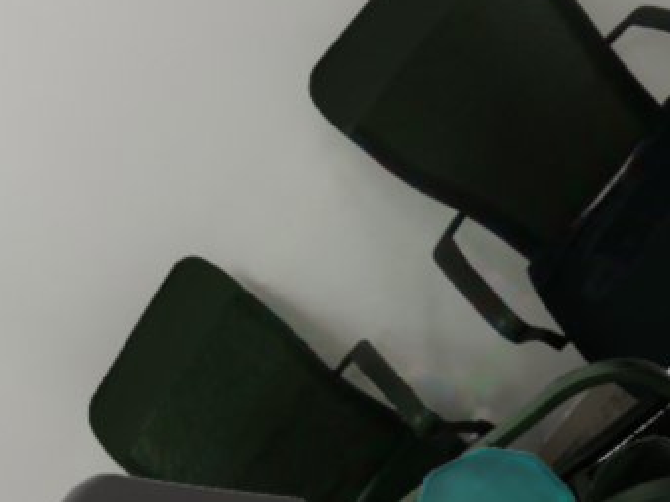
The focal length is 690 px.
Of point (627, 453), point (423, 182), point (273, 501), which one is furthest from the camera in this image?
point (423, 182)

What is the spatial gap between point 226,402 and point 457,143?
65.1cm

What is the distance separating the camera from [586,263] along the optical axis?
124.8 centimetres

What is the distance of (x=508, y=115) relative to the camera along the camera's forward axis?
3.899 feet

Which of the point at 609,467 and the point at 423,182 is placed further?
the point at 423,182

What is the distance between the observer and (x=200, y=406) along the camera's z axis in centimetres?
132.2

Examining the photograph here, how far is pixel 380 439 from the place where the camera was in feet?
4.468

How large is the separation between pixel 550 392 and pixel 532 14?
967 mm

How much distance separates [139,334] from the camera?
1331 mm

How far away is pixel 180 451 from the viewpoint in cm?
132.9

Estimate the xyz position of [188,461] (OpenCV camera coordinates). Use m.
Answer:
(-0.299, 0.415, 1.327)

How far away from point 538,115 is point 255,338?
659mm

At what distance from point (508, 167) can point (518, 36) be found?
237mm

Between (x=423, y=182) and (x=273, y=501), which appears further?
(x=423, y=182)

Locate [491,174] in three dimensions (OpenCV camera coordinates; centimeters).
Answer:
(27.7, -13.6, 120.7)

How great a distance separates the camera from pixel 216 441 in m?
1.320

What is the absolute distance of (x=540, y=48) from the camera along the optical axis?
1162 millimetres
